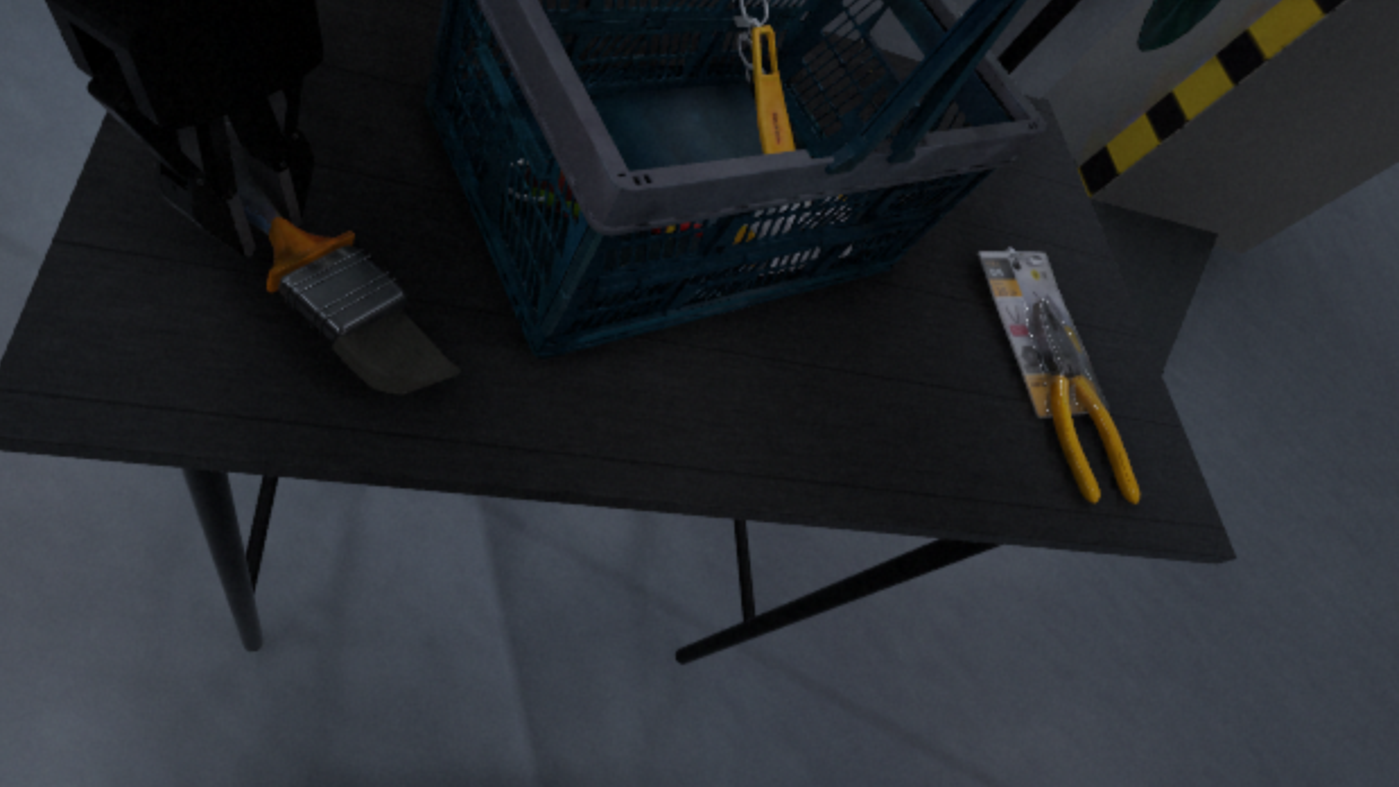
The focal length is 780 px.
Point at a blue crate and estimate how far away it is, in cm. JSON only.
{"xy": [588, 270], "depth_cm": 38.0}
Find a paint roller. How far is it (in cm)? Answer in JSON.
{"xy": [774, 123], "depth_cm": 51.5}
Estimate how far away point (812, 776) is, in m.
1.25
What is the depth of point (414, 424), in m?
0.40
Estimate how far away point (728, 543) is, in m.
1.40
